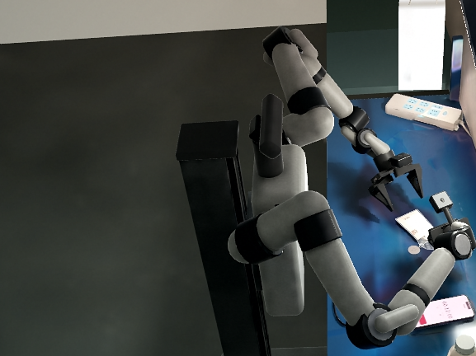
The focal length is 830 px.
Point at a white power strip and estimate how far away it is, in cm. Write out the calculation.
Pixel: (410, 106)
Endpoints: (387, 102), (463, 122)
Size in the image = sqrt((463 - 387)^2 + (122 - 102)^2) = 79 px
Real size: about 23.6 cm
Depth = focal length * real size / size in the image = 830 * 23.6 / 79 = 247.9 cm
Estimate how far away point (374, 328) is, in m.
1.63
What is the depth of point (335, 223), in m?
1.65
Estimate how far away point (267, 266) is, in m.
1.90
